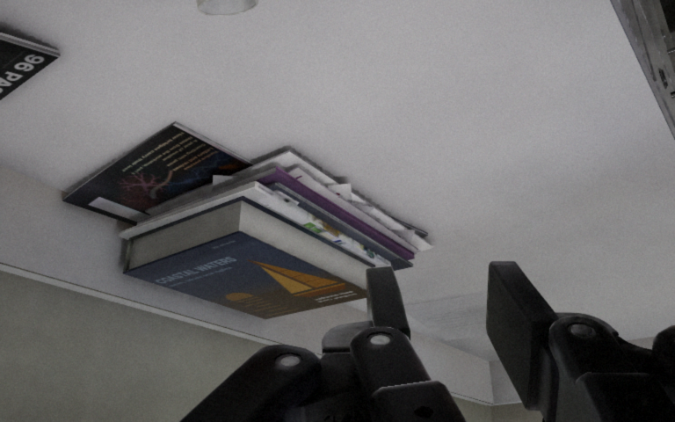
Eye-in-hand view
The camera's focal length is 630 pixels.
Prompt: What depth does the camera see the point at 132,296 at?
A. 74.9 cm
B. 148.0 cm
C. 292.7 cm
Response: A.

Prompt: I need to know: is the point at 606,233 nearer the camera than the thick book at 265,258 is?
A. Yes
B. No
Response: B.

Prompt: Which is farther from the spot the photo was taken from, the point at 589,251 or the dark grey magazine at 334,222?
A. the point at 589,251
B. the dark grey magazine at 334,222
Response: A.

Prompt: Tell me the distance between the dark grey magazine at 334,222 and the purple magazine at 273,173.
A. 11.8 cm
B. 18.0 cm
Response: A.

